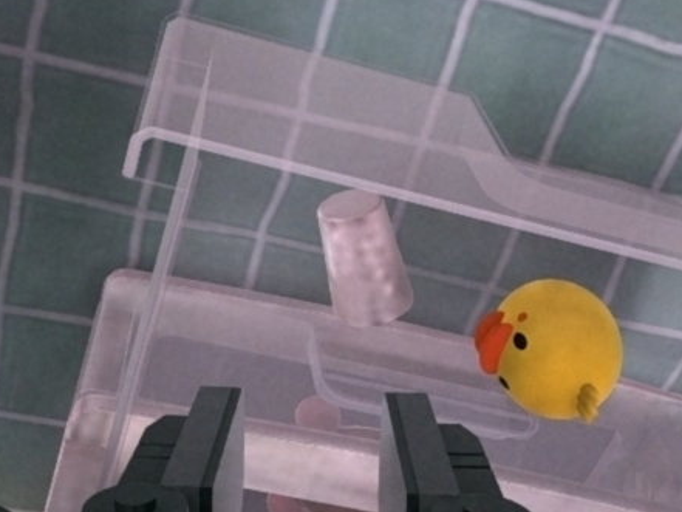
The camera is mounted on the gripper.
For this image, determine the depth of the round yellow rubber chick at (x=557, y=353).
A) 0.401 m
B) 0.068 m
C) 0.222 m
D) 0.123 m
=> C) 0.222 m
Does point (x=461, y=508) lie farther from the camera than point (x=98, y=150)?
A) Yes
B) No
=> B) No
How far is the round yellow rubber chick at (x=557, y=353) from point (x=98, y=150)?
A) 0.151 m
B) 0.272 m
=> A) 0.151 m
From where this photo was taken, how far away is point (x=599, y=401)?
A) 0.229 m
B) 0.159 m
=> A) 0.229 m
